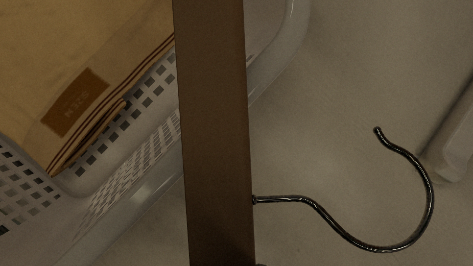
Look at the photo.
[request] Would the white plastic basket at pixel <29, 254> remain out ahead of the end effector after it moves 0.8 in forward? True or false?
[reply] True
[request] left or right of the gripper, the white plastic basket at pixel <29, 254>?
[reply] Left, as far as I can tell.
